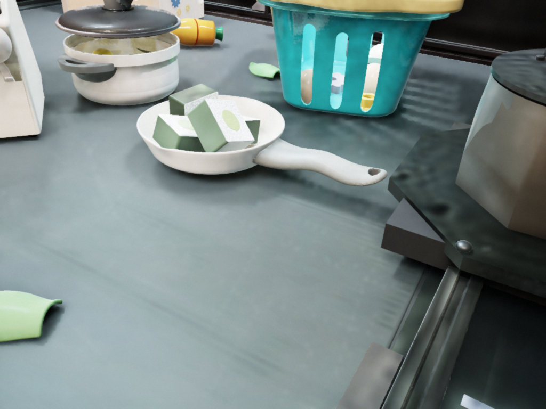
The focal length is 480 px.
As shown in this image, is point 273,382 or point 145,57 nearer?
point 273,382

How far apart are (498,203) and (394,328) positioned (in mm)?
96

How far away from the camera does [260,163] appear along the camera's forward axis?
0.36 meters

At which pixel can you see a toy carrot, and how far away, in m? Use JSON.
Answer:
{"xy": [203, 30], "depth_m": 0.673}

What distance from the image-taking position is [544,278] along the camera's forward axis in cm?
23.7

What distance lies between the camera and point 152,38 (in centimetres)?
55.2

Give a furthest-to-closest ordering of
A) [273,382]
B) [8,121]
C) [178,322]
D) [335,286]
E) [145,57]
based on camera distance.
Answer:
[145,57]
[8,121]
[335,286]
[178,322]
[273,382]

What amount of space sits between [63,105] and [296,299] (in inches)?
13.77

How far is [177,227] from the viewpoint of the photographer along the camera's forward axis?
12.61 inches

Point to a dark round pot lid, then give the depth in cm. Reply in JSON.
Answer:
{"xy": [125, 25], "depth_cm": 44.8}

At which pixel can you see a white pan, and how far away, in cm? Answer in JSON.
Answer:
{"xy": [283, 153], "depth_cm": 36.0}

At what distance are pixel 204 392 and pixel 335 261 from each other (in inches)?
4.64

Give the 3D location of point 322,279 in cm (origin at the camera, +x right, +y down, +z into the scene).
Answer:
(2.9, 4.4, 28.3)

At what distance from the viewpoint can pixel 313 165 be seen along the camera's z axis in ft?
1.14

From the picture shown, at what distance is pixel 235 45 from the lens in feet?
2.33

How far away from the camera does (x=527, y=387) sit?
0.746 ft

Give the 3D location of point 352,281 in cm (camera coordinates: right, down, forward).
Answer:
(4.7, 4.5, 28.3)

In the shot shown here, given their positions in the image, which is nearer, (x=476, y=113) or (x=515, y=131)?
(x=515, y=131)

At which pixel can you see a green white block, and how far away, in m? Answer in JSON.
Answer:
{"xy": [224, 136], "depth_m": 0.341}

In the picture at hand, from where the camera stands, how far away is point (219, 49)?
2.252 feet

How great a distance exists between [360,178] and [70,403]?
22.2 cm
